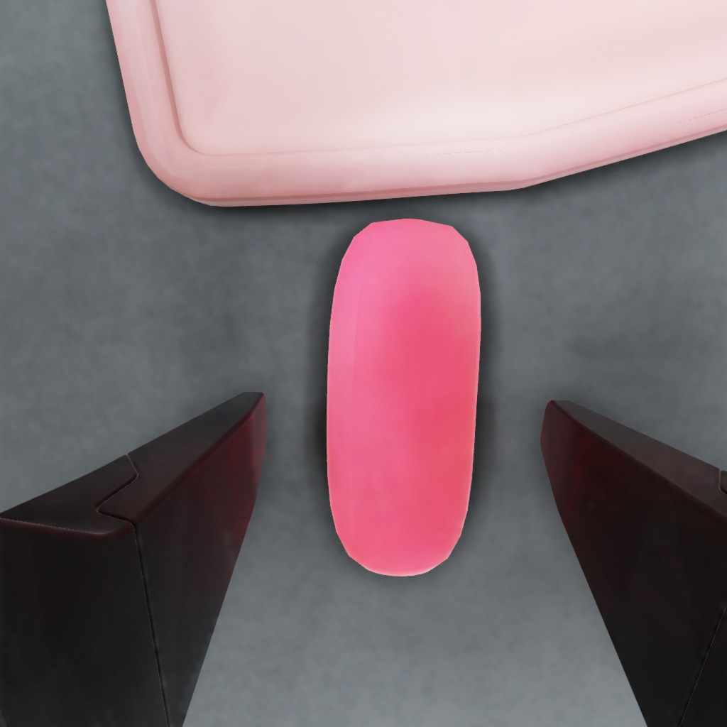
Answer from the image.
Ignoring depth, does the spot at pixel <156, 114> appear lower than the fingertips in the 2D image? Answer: No.
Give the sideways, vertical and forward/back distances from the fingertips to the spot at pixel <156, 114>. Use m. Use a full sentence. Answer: The gripper-frame move from the fingertips to the spot at pixel <156, 114> is 0.048 meters to the left, 0.055 meters up and 0.021 meters forward.
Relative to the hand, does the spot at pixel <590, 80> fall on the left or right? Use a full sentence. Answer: Measured against the claw, the spot at pixel <590, 80> lies right.
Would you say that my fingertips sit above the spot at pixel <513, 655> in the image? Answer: Yes.
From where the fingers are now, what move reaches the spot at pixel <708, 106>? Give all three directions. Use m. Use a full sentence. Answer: Relative to the jaws and in their own frame, the spot at pixel <708, 106> is 0.058 meters to the right, 0.057 meters up and 0.022 meters forward.
